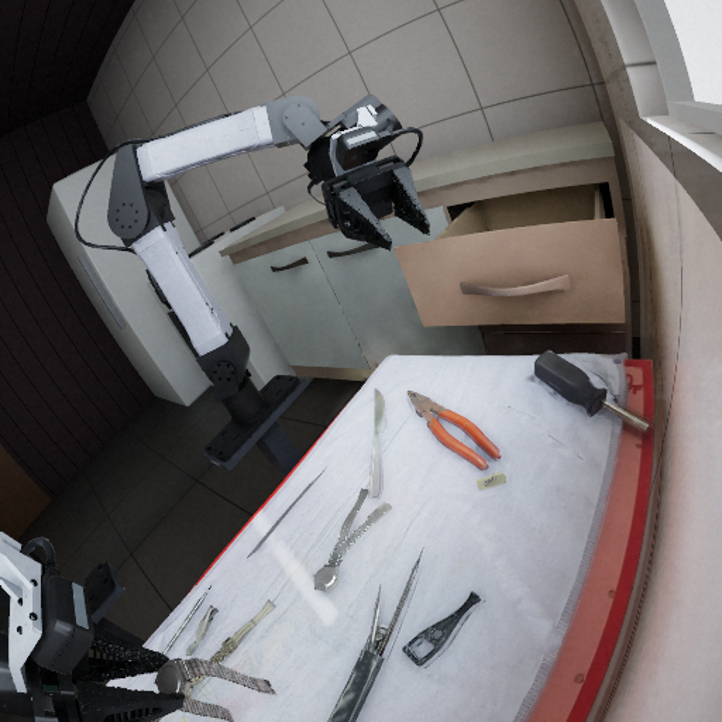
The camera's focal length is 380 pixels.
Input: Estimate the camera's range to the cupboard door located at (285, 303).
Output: 124.7 cm
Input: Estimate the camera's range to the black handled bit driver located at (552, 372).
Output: 40.0 cm
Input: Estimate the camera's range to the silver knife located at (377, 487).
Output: 40.1 cm
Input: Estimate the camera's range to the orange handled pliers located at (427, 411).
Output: 46.2 cm
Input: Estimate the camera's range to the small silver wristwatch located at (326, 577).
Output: 32.0 cm
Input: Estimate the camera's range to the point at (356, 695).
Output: 21.0 cm
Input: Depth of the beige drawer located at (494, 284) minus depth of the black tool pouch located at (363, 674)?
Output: 31.0 cm
